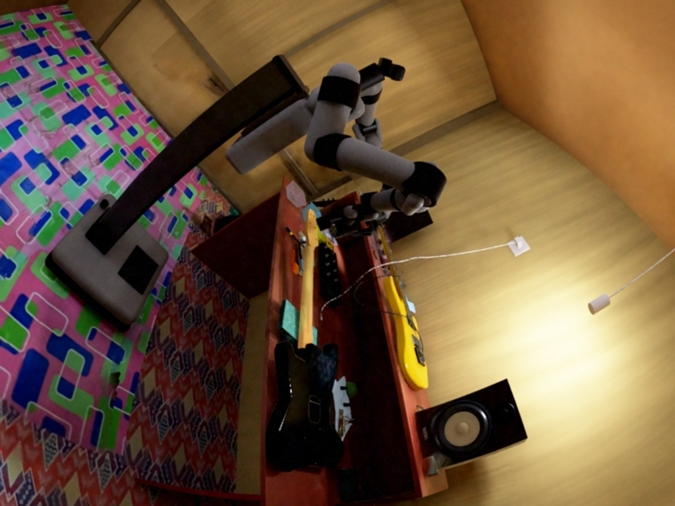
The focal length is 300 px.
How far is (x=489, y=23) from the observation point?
1377mm

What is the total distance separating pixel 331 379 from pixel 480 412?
0.457 m

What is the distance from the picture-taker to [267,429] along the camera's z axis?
597 mm

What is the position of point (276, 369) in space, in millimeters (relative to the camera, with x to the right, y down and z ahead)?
(-156, 297, 716)

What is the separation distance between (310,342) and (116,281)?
864mm

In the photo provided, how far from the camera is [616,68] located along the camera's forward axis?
0.660m

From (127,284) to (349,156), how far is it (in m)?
1.075

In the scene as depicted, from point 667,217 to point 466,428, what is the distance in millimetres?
1255

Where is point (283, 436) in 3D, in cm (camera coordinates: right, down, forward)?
(-12.4, 41.9, 58.9)

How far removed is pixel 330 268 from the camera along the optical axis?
142.6 cm

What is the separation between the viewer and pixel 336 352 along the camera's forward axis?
0.945 m

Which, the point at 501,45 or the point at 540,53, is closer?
the point at 540,53

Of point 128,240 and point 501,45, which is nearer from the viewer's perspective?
point 128,240

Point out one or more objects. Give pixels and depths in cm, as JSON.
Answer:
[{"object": "yellow electric guitar", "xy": [410, 364], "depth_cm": 90.2}, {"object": "speaker", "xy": [447, 437], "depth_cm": 71.2}]

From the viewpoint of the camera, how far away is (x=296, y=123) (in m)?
0.742

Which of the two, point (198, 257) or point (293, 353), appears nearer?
point (293, 353)

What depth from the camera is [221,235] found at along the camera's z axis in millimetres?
1722

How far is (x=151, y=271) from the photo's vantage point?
1.203 metres
